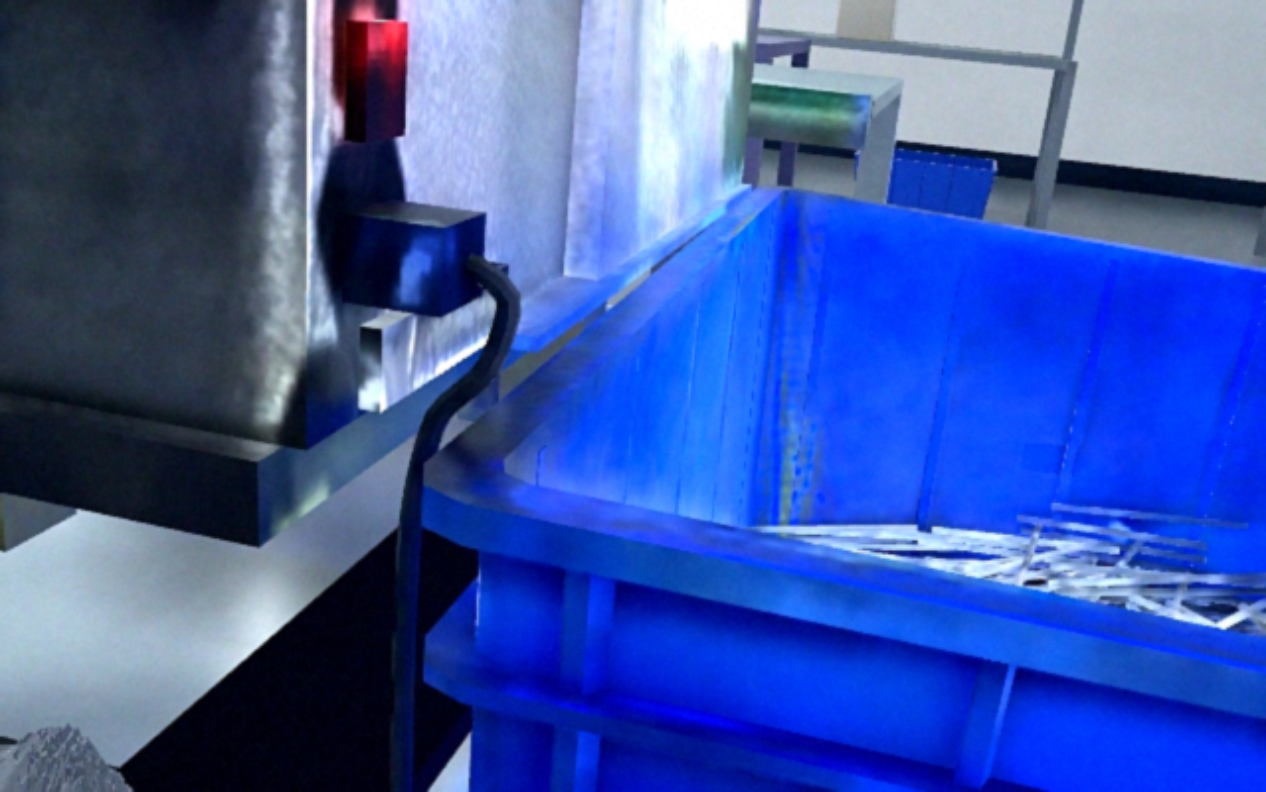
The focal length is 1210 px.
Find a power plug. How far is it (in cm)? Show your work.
Location: (402, 256)
Endpoints: (342, 252), (466, 263)
Apparent size = sqrt((466 - 342)^2 + (263 - 252)^2) = 124 px
True size ≈ 2.9 cm
Depth = focal length * true size / apparent size = 1210 * 2.9 / 124 = 28.3 cm
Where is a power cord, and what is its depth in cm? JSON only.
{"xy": [402, 610], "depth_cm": 33.0}
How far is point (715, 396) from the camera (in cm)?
61.3
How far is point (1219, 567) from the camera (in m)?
0.75
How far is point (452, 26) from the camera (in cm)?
32.8
